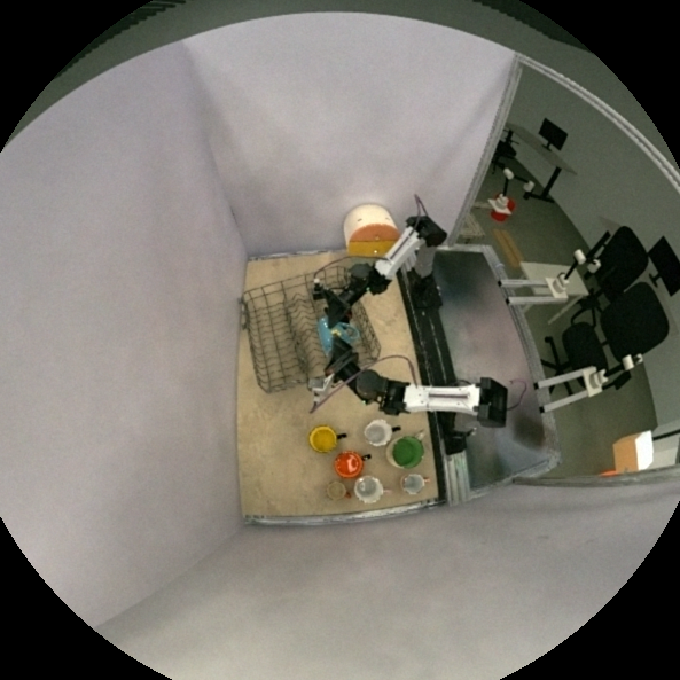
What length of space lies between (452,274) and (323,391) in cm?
91.7

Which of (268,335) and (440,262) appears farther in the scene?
(440,262)

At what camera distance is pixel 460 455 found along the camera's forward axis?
836 mm

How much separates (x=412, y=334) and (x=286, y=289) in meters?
0.575

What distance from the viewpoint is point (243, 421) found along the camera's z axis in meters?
0.889

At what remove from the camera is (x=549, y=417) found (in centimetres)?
87.8

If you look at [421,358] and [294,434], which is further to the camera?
[421,358]

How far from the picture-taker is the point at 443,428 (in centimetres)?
87.1

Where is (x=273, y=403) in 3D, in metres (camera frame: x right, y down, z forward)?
(-0.242, 0.231, 0.921)

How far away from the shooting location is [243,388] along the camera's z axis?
37.06 inches

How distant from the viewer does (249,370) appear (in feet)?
3.184

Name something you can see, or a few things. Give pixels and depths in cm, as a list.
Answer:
- blue cup (327,334): 73.9 cm
- orange cup (343,466): 82.5 cm
- yellow cup (323,437): 86.6 cm
- grey dish rack (240,301): 99.6 cm

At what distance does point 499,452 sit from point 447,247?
102.7 centimetres

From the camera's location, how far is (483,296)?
44.58 inches

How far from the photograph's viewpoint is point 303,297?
1.110 m

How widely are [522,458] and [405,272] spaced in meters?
0.976

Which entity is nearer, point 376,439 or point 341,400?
point 376,439

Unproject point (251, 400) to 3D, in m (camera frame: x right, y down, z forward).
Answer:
(-0.327, 0.227, 0.922)
